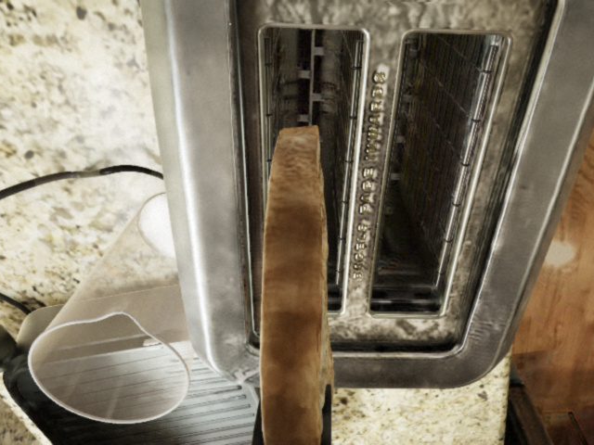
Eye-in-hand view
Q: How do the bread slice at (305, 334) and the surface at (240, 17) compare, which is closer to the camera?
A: The bread slice at (305, 334).
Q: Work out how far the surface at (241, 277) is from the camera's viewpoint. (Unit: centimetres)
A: 22.4 cm.
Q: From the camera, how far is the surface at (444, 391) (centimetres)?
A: 57.2 cm.
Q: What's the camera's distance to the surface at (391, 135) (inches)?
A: 7.6 in.
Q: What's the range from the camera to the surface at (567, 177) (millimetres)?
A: 189 mm.
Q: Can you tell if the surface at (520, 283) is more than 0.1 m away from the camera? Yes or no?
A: Yes.
